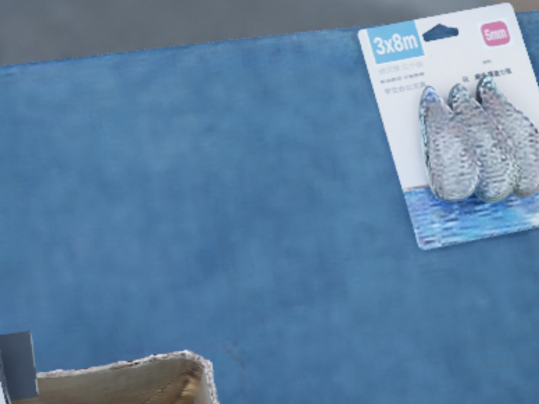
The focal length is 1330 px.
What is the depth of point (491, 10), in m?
1.005
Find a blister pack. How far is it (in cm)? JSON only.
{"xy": [464, 96], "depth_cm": 95.3}
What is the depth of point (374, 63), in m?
0.971
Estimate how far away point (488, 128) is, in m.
0.945
